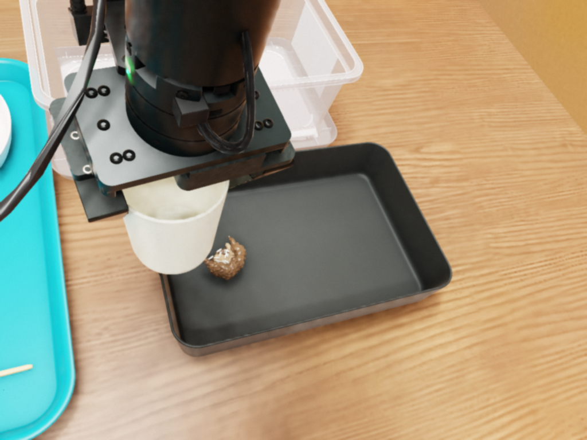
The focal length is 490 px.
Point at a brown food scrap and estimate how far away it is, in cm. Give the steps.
Location: (219, 264)
Opposite edges: (212, 274), (242, 245)
Size in pixels = √((242 - 212)² + (274 - 245)²) = 42 px
Actual size ≈ 3.9 cm
Depth = focal length × actual size / size in pixels = 490 × 3.9 / 42 = 45.5 cm
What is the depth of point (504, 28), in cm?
80.2
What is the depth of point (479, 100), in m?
0.693
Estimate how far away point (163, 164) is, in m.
0.239
